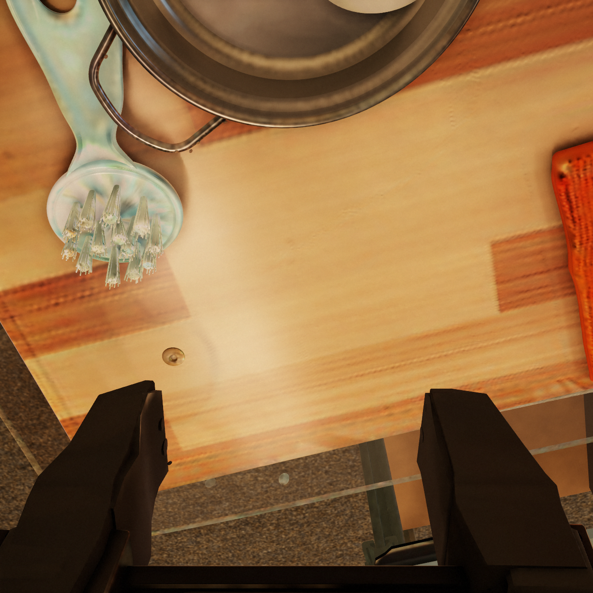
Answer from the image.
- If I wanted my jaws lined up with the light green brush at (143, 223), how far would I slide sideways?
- left by 43 millimetres
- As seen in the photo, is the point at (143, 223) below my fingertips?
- no
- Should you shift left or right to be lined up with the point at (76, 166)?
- left
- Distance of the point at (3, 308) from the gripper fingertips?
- 143 millimetres
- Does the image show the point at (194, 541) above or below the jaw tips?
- below
